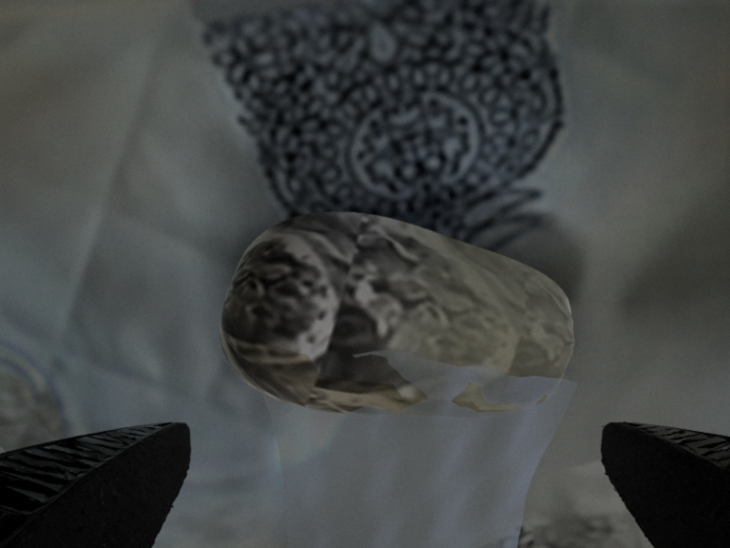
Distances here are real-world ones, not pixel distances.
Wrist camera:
- How far apart, point to point, are the spot at (x=98, y=506) and the spot at (x=157, y=528)? Answer in a sentence.
- The distance separating the spot at (x=98, y=506) and the spot at (x=157, y=528) is roughly 27 mm.
- From the camera's point of view, how much farther is the spot at (x=238, y=303) than the spot at (x=98, y=506)? Answer in a sentence.
- How much farther the spot at (x=238, y=303) is than the spot at (x=98, y=506) from the camera: 38 mm.
- Given the spot at (x=110, y=482) and the spot at (x=264, y=383), return the one closer to the camera. Answer in a sentence.
- Looking at the spot at (x=110, y=482) and the spot at (x=264, y=383), the camera sits closer to the spot at (x=110, y=482).
